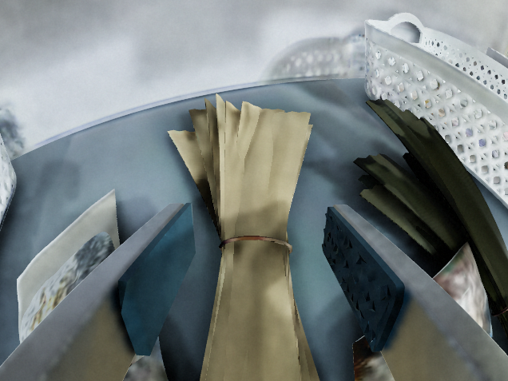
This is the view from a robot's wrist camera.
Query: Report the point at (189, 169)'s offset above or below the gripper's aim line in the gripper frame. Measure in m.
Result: Up by 0.015 meters.
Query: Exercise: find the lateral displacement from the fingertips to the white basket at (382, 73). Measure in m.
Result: Right by 0.100 meters.
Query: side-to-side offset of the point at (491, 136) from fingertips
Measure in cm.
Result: Right by 15.7 centimeters.
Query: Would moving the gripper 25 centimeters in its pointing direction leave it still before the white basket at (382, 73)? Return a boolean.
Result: False
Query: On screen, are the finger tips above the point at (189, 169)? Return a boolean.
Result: False.
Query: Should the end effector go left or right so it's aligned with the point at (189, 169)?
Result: Left.
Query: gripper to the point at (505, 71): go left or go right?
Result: Right.
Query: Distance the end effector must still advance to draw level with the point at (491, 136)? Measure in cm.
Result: About 3.8 centimeters.
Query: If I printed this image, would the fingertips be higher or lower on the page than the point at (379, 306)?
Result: Higher.
